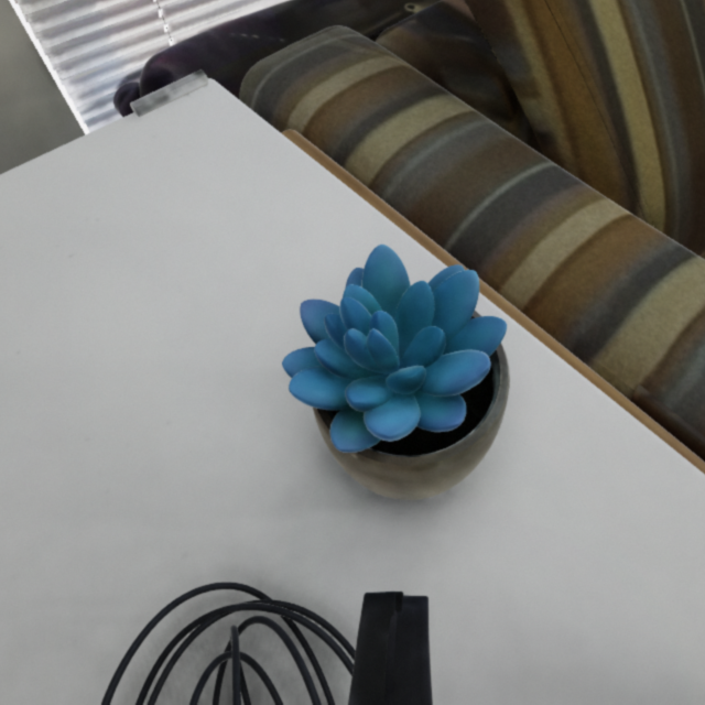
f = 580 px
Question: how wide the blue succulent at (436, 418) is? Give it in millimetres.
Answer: 57 mm

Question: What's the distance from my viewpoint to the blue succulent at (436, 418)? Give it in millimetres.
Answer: 146 mm

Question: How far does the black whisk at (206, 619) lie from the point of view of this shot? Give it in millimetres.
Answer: 158 mm

